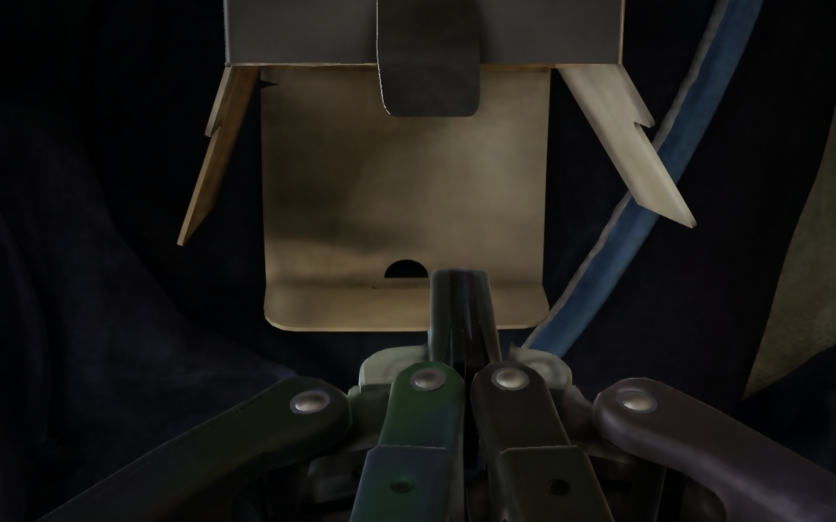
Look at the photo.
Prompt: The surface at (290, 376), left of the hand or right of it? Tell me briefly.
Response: Left for the surface at (290, 376).

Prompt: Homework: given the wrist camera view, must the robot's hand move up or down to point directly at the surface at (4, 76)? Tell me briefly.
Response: Up, toward the surface at (4, 76).

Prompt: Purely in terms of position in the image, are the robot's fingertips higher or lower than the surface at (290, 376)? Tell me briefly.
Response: In the image, the robot's fingertips appear higher than the surface at (290, 376).

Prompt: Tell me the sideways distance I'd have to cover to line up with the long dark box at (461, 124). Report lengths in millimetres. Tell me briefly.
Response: Close to 5 millimetres right.

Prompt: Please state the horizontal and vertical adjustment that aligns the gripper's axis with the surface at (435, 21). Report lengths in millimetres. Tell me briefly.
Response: 4 millimetres left and 51 millimetres up, then it's aligned.

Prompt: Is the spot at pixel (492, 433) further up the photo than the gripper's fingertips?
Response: No.

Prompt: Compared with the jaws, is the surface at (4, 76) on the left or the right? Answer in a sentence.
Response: Pretty sure it's left.

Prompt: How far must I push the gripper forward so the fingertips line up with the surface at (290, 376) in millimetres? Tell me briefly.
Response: 66 millimetres in the pointing direction.

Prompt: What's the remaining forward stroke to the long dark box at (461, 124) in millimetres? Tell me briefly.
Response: 95 millimetres forward.

